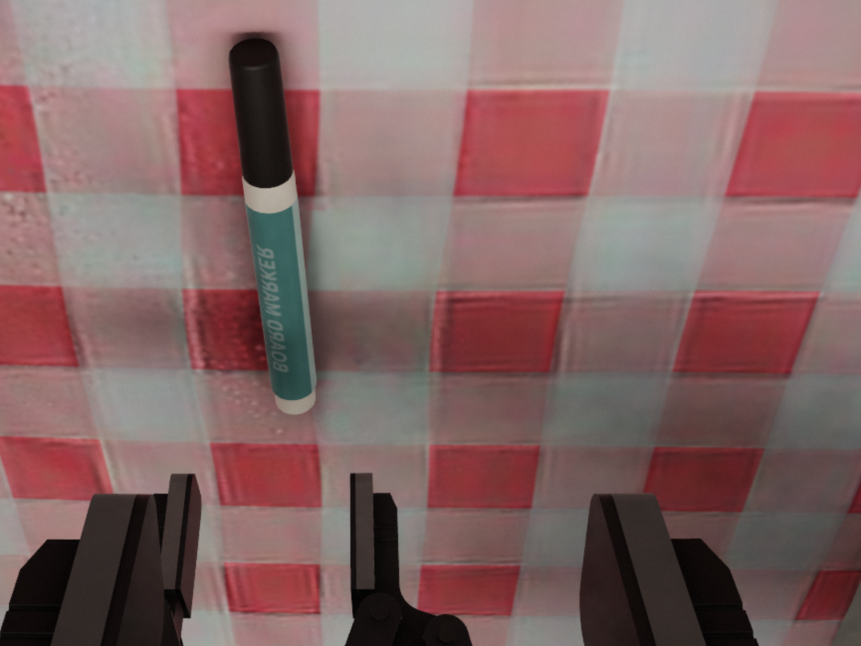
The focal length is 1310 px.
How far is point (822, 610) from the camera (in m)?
0.56
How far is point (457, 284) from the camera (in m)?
0.42
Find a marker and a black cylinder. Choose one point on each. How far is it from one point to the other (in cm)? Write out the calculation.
Marker: at (279, 223), depth ≈ 38.6 cm
Black cylinder: at (257, 57), depth ≈ 34.9 cm
Offset in the image plane ≈ 4.3 cm
Depth offset = 38.6 − 34.9 = 3.7 cm
Straight-line distance = √(offset in the image plane² + depth offset²) = √(4.3² + 3.7²) = 5.7 cm
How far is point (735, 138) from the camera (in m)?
0.38
